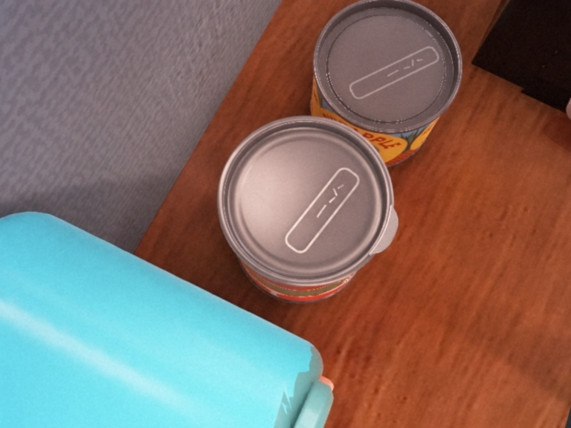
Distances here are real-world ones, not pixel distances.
Kindly provide the distance between the spot at <151, 67> and the spot at <459, 180>. Tell me briefly.

Best guess: 173 mm.

distance the spot at <369, 251> and the spot at <331, 322>
Tell me briefly.

84 mm

depth from camera for the spot at <244, 47>
Tell me briefly.

Close to 315 mm.

The spot at <117, 315> or the spot at <369, 251>: which one is nearer the camera? Tell me briefly.

The spot at <117, 315> is closer.

what depth is the spot at <459, 180> at
Tell me briefly.

Its depth is about 311 mm.

Are the camera and the spot at <331, 322> less than 140 mm apart?

No.

what depth is the spot at <151, 67> at
Tell me briefly.

Roughly 221 mm.

Please tell me the depth of the spot at <185, 302> as seen from the camera. Tell me briefly.

157 mm, roughly.

